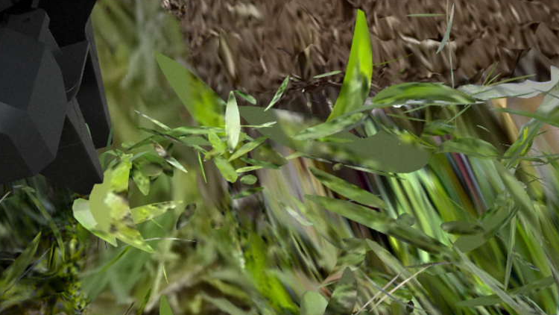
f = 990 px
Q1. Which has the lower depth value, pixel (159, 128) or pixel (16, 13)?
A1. Pixel (16, 13) sits closer.

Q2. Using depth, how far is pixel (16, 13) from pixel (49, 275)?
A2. The distance is about 22.0 cm.

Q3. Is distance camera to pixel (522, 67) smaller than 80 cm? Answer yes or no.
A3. Yes.

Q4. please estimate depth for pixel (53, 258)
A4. It's about 52.4 cm away.

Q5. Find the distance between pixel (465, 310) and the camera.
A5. Depth: 48.4 cm.

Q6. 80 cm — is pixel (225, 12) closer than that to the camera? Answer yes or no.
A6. Yes.

